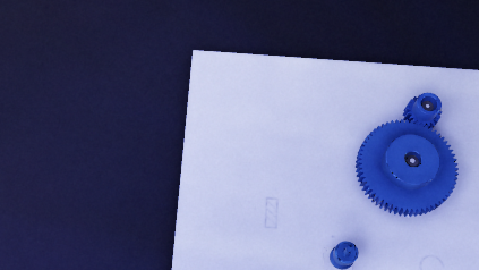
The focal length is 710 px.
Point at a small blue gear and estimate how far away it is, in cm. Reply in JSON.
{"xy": [410, 112], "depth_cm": 45.7}
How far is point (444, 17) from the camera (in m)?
0.501
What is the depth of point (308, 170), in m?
0.455
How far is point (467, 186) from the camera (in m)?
0.450
